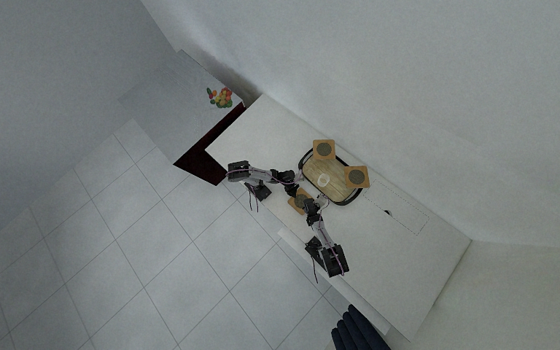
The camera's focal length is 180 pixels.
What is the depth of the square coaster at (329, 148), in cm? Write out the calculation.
True size ~ 15.1 cm
Edge pixels: (312, 149), (335, 149)
Size in pixels = 335 - 312 = 23 px
Distance = focal length * true size / size in pixels = 180 * 15.1 / 23 = 118.2 cm
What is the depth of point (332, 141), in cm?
122.8
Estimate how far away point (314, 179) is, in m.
1.289
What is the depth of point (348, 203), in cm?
118.3
